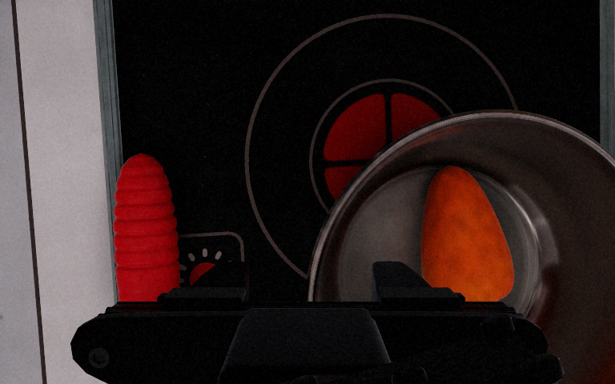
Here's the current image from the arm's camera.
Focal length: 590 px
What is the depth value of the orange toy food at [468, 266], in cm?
19.9 cm
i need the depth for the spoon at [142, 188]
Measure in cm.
20.1 cm
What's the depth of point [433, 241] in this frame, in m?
0.207 m
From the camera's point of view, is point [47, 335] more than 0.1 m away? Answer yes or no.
Yes
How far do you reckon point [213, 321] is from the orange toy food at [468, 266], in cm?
10.8 cm
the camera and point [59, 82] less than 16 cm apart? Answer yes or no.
No
